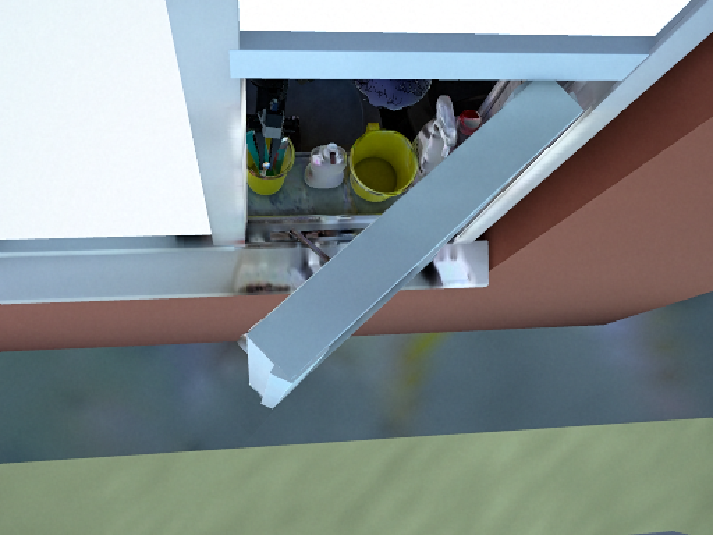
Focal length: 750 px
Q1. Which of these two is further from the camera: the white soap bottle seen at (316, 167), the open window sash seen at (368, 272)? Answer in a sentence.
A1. Of the white soap bottle seen at (316, 167) and the open window sash seen at (368, 272), the camera is farther from the white soap bottle.

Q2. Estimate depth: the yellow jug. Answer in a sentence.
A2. Along the camera's viewing axis, the yellow jug is 1.69 metres out.

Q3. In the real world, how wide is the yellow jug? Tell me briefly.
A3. The width of the yellow jug is about 0.15 metres.

